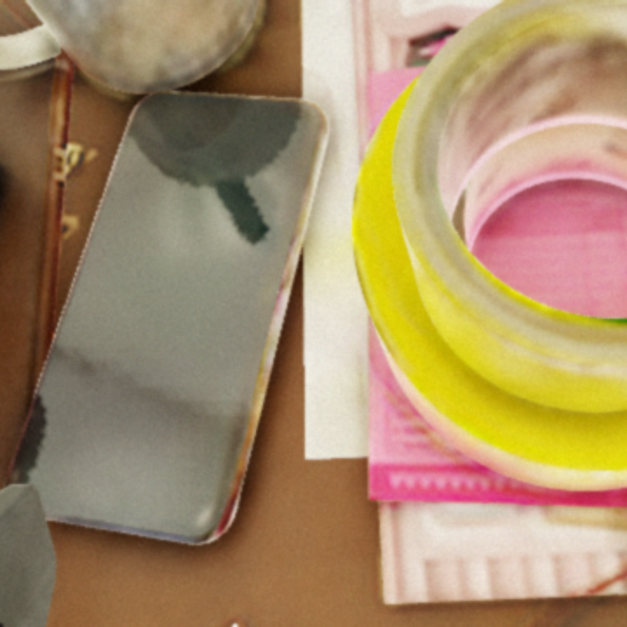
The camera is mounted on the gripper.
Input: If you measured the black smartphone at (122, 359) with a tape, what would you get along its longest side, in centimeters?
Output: 15.6 cm
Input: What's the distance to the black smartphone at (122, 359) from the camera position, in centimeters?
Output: 28.7 cm
